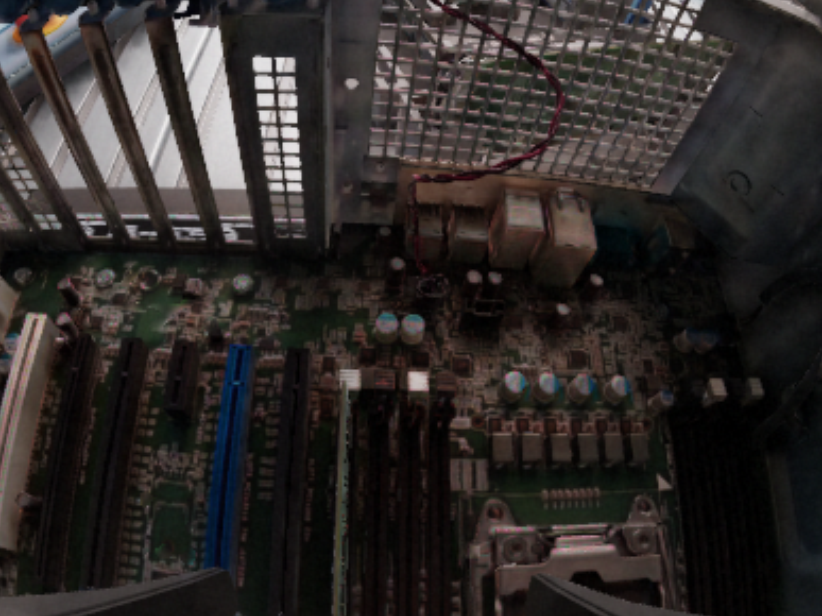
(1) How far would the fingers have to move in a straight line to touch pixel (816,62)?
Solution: 188 mm.
